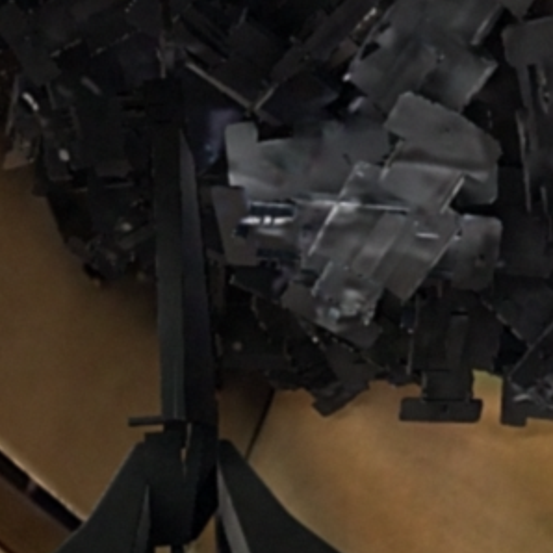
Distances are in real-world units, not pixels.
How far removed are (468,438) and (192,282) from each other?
354mm

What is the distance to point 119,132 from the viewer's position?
0.334 metres

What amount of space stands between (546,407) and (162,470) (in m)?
0.294

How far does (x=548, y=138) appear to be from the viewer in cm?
22.1

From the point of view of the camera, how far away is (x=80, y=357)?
41.0 cm

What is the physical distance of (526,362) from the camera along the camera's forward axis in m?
0.282

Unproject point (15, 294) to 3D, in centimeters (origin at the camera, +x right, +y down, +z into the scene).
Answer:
(-17.7, 1.2, 38.1)

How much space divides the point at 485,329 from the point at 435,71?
0.147 meters

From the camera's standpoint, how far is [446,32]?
214 mm

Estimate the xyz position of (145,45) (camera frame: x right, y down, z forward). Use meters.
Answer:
(-0.070, -0.130, 0.313)

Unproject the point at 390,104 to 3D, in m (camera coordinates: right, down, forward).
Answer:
(0.049, -0.070, 0.240)

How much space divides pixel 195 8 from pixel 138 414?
31.2 cm

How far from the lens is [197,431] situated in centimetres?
9.5

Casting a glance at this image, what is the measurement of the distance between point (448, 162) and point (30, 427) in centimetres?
29.9

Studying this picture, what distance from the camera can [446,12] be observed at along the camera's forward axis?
0.686ft

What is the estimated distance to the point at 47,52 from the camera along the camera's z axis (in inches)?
11.33

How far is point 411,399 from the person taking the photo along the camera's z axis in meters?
0.338
